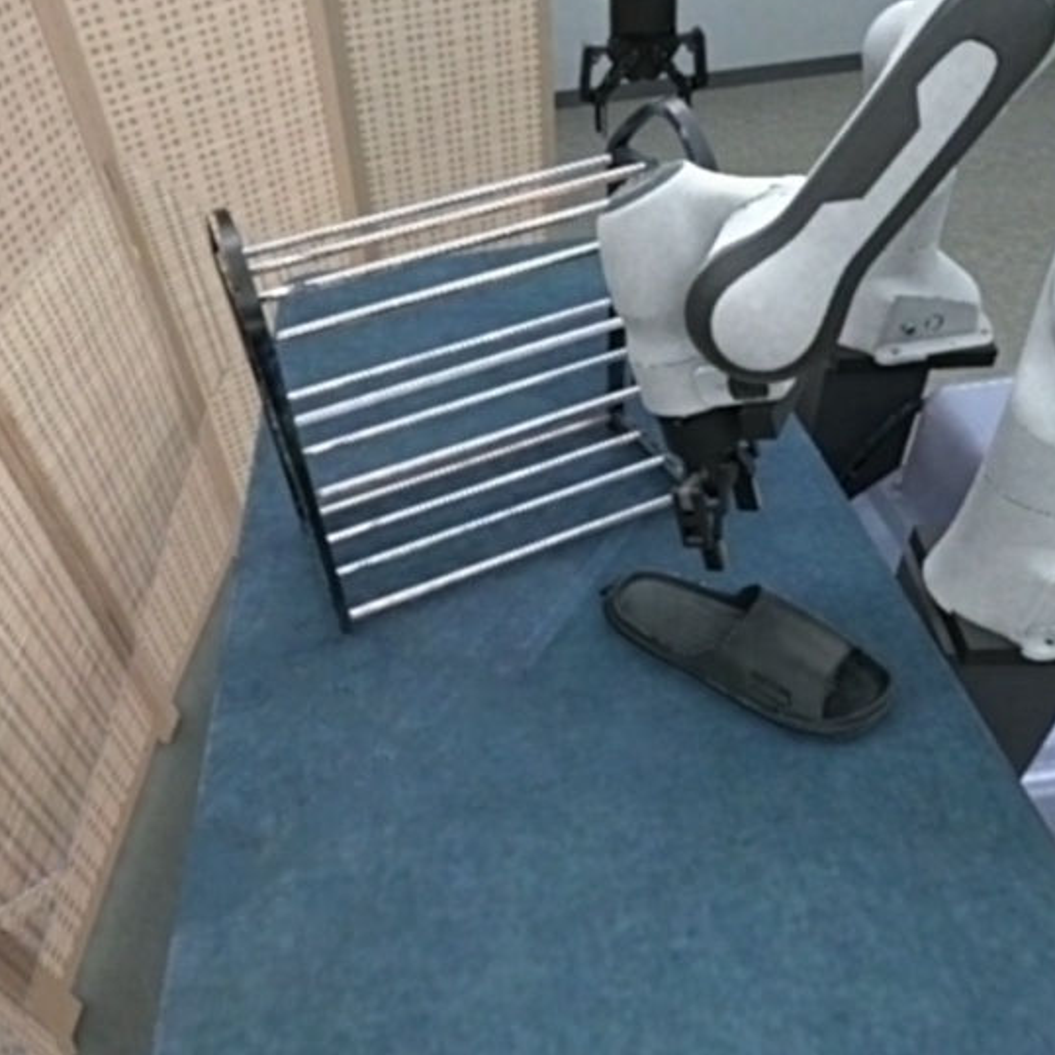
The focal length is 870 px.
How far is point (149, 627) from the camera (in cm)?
165.5
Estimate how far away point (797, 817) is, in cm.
72.7
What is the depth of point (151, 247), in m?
1.626
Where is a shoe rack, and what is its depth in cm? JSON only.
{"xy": [304, 498], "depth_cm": 79.4}
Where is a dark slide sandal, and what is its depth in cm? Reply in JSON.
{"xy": [701, 631], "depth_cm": 86.2}
